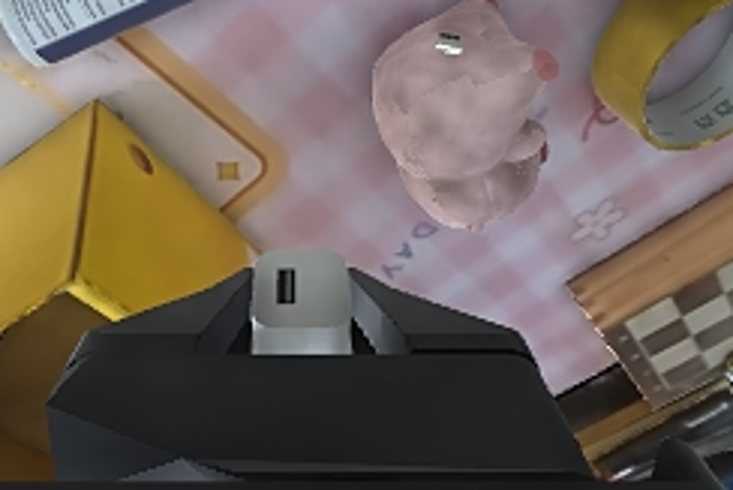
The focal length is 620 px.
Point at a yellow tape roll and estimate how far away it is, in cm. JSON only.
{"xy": [623, 88], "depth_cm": 30.5}
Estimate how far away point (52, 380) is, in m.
0.392
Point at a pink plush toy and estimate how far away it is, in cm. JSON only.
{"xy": [446, 118], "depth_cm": 24.6}
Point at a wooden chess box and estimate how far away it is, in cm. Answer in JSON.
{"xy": [728, 251], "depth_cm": 38.5}
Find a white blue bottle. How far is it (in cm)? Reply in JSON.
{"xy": [115, 4], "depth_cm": 22.9}
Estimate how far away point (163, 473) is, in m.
0.084
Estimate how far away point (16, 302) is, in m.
0.205
